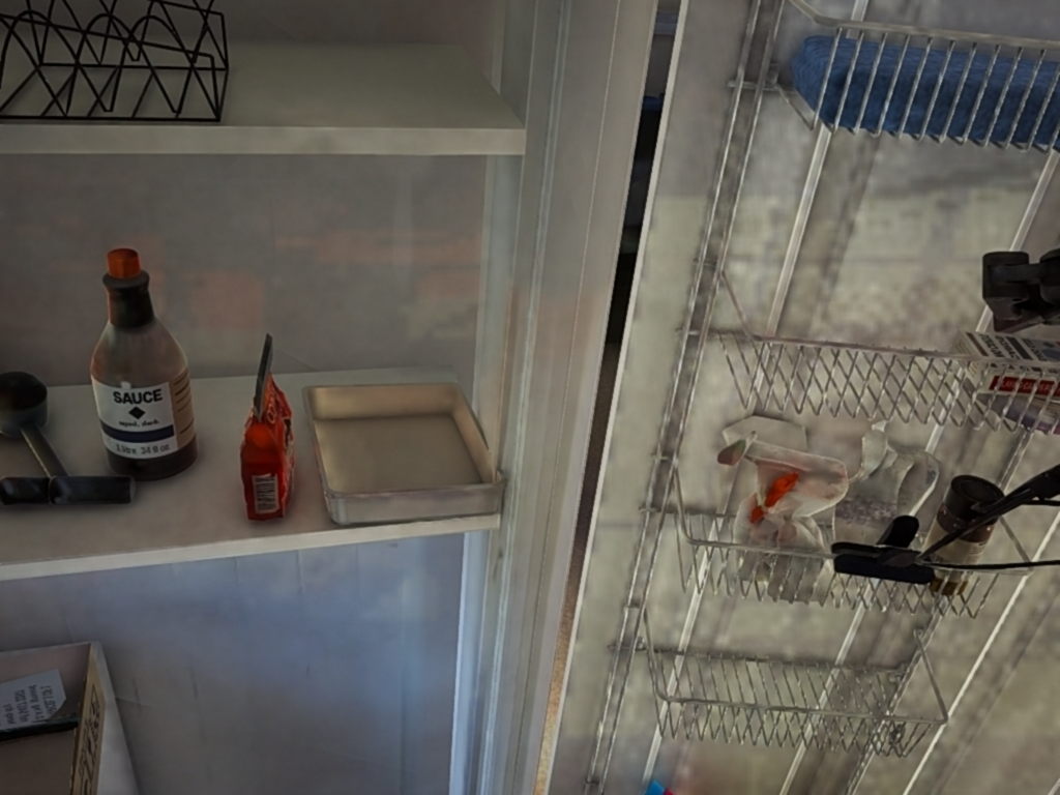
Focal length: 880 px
The beige tray @ (407, 441) measures 17.5 centimeters across.
Taking its longest dimension, the sauce bottle @ (165, 445) measures about 23.5 centimeters.
Out of the wire stand @ (217, 112) and the red coffee bag @ (262, 484), closest to the camera is the wire stand.
The camera depth at the beige tray @ (407, 441) is 97.5 centimeters.
